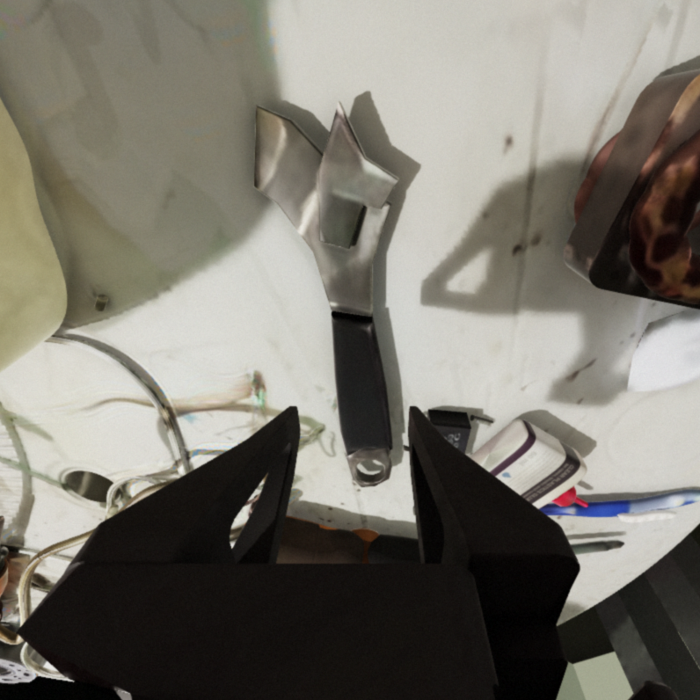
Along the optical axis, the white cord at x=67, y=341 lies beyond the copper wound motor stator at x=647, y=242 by 10.6 centimetres.
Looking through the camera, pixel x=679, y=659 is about 40.2 centimetres away.
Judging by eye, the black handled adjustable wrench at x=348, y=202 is 15.5 centimetres from the camera.
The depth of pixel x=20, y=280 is 17.2 centimetres.
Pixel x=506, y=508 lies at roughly 6.9 centimetres from the camera.
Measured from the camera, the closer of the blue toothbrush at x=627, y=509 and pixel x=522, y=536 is pixel x=522, y=536.
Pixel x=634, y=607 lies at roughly 43.9 centimetres from the camera.
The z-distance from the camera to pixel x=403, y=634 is 5.2 centimetres.
